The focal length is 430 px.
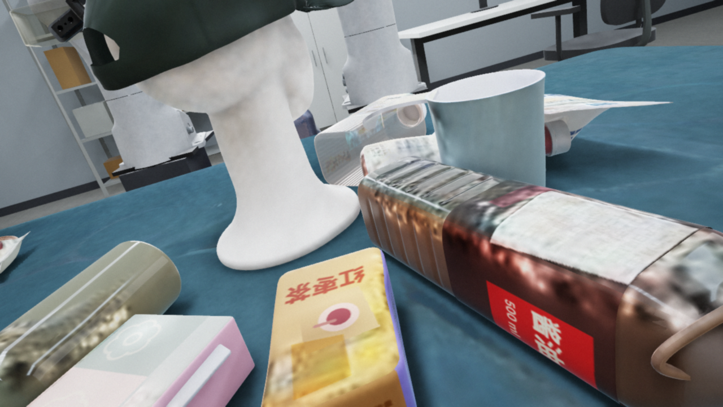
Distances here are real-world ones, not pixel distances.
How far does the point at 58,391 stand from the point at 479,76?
33.1 centimetres

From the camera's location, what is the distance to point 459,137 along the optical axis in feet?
0.93

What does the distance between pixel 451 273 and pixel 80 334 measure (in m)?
0.22

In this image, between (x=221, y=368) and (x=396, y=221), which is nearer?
(x=221, y=368)

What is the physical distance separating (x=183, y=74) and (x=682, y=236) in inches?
12.36

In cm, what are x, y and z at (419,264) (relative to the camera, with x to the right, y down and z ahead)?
(3.7, 3.9, 27.2)

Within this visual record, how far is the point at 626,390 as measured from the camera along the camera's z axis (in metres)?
0.16

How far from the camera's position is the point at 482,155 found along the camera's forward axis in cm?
28.1

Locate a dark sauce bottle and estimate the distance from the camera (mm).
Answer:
(630, 310), 147 mm

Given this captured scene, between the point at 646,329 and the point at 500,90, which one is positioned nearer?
the point at 646,329

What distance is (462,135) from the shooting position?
0.28 m

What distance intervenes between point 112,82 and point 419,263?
10.12 inches

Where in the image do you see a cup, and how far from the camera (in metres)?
(465, 121), 0.274 metres

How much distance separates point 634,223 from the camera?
17.7 centimetres

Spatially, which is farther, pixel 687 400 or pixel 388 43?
pixel 388 43

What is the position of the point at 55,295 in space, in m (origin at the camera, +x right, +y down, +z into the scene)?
(-0.188, 0.057, 0.261)

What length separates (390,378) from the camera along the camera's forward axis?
16.5cm

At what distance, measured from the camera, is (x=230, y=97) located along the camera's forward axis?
0.35 metres

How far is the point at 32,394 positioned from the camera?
0.22 m
